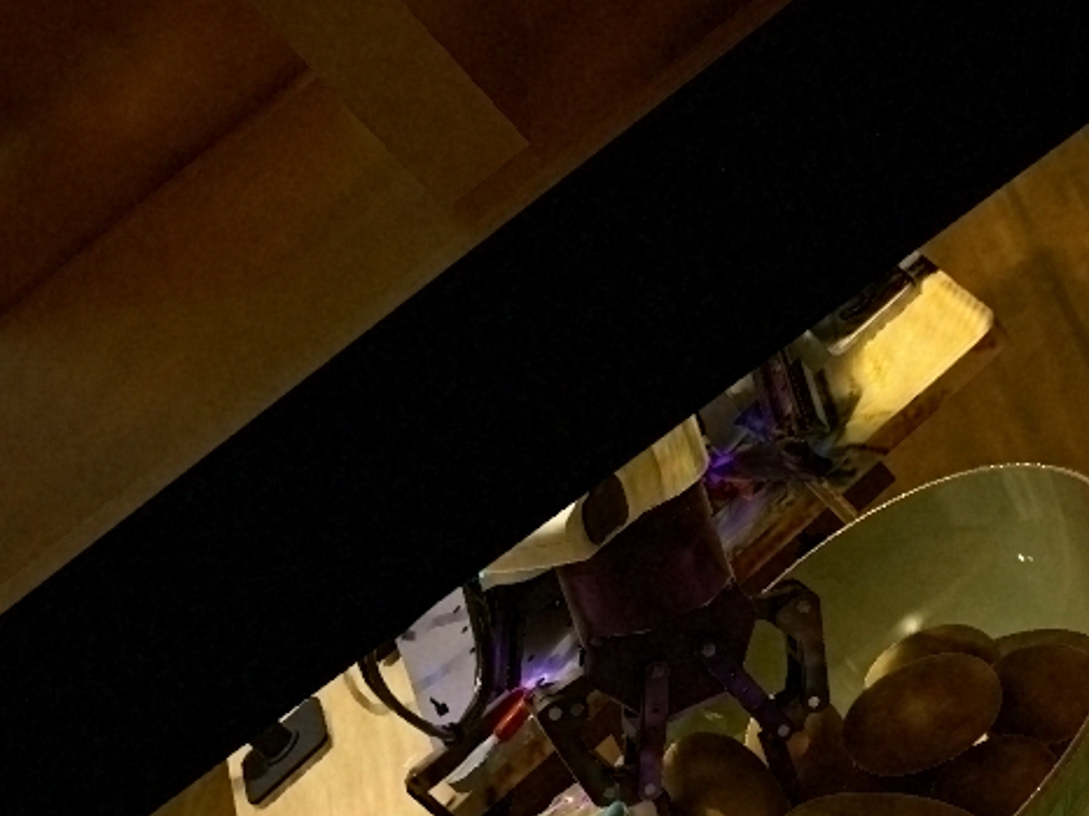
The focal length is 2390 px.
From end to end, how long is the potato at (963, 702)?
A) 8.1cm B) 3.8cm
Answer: A
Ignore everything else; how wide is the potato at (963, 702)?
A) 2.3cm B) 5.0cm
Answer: B
